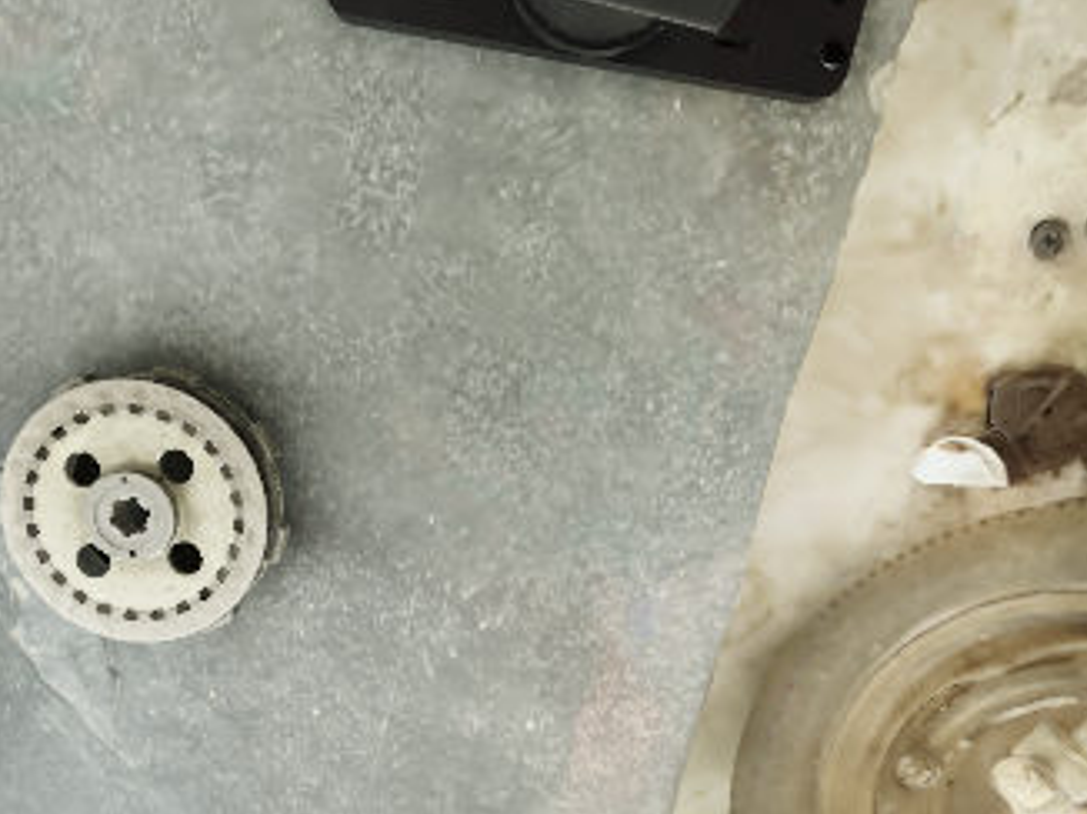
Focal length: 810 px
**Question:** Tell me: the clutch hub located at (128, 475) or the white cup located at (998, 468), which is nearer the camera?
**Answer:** clutch hub

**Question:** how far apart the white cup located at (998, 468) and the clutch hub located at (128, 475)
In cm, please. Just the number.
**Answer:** 57.7

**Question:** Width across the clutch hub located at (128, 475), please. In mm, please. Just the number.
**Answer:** 84

